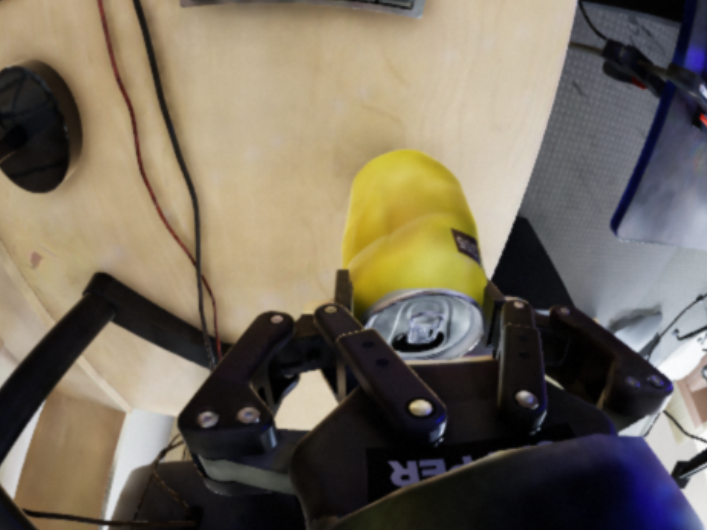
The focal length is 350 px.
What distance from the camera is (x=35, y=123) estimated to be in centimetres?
17.4

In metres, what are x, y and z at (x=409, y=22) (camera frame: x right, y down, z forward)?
(0.032, -0.145, 0.171)

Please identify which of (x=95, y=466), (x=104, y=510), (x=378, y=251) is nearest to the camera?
(x=378, y=251)

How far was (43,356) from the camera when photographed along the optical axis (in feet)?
0.72

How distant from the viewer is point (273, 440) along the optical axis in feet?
0.24

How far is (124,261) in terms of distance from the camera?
0.993ft

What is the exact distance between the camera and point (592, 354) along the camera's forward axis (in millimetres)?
96

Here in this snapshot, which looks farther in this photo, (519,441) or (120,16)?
(120,16)

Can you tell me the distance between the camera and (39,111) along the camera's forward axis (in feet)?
0.55

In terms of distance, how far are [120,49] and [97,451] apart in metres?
0.70

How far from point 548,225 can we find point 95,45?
140.6 cm

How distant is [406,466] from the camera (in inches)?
2.45

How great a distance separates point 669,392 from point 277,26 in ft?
0.82

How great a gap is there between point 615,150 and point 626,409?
1.32 metres

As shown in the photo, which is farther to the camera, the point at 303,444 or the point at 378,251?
the point at 378,251

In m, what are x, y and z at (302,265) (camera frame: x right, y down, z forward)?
(-0.046, 0.001, 0.308)

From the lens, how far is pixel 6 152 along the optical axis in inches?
6.38
